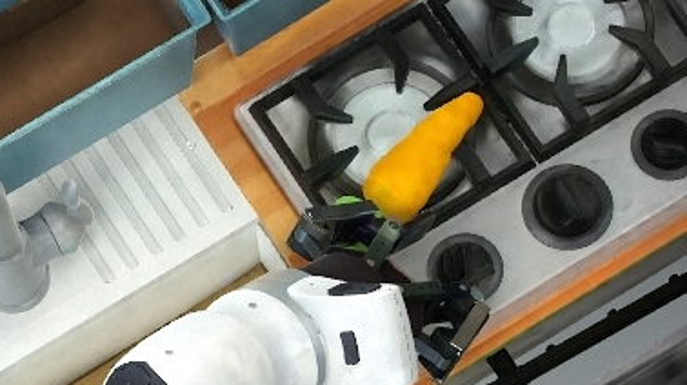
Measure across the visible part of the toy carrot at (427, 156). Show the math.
Real span ≈ 3.3 cm
Endpoints: (407, 136), (443, 172)
Span in the image = √((443 − 407)² + (172 − 136)²) = 51 px
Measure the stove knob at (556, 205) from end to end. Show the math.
Real span ≈ 4.5 cm
Endpoints: (532, 205), (601, 205)
Span in the image = 601 − 532 = 69 px
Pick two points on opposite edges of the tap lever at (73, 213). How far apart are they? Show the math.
Real span ≈ 3.1 cm
Endpoints: (49, 227), (90, 205)
Span in the image = √((90 − 49)² + (227 − 205)²) = 47 px
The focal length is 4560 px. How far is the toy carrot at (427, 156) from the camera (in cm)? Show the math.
Depth = focal length × real span ÷ span in the image = 4560 × 3.3 ÷ 51 = 295.1 cm
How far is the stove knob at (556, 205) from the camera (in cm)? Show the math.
Depth = focal length × real span ÷ span in the image = 4560 × 4.5 ÷ 69 = 297.4 cm
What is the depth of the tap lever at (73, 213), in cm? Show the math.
Depth = focal length × real span ÷ span in the image = 4560 × 3.1 ÷ 47 = 300.8 cm
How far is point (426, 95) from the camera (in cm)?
301.9
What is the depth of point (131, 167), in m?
3.045
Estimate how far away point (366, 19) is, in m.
3.063
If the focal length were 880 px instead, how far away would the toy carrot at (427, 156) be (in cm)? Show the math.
Depth = focal length × real span ÷ span in the image = 880 × 3.3 ÷ 51 = 56.9 cm
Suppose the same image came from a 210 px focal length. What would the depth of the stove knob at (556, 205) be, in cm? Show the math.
Depth = focal length × real span ÷ span in the image = 210 × 4.5 ÷ 69 = 13.7 cm
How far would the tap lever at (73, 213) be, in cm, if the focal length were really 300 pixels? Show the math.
Depth = focal length × real span ÷ span in the image = 300 × 3.1 ÷ 47 = 19.8 cm
